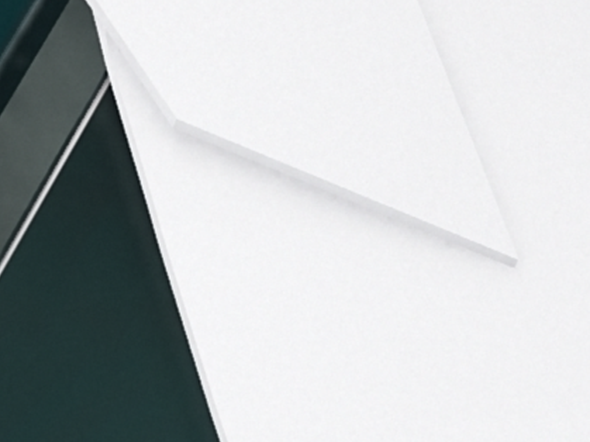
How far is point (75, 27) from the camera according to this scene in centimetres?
89.9

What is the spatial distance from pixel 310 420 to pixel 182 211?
46 millimetres

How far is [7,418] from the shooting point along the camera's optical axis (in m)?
0.771

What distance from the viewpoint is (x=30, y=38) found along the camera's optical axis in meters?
0.861

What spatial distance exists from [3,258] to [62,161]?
0.092 ft

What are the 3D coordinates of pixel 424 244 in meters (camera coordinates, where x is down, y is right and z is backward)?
(0.004, 0.021, -0.830)

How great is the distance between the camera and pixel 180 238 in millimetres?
810

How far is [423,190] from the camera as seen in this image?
32.86 inches

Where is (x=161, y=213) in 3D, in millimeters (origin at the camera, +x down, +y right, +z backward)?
(-1, -21, -813)

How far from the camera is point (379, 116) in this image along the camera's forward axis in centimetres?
84.4

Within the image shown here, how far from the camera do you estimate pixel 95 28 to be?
90.0 centimetres

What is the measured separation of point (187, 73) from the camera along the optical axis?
0.834 meters

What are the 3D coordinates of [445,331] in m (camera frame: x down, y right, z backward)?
(0.018, 0.024, -0.815)

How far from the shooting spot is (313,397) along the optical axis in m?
0.793
